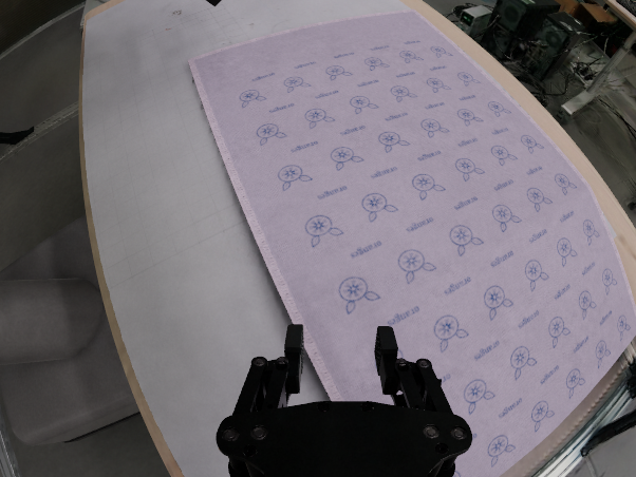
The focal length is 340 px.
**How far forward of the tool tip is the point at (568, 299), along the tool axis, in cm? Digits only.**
8.9

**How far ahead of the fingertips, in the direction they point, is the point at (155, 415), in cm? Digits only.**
1.4

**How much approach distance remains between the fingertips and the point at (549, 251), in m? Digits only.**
0.115

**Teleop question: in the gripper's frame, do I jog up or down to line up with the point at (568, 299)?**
down

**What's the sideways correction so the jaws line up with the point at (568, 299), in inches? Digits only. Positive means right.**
+8.8

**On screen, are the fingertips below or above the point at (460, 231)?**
below

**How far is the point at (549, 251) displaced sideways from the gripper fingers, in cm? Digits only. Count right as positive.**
+20.3

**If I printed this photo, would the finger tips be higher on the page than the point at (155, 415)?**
yes

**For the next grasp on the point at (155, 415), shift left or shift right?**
left

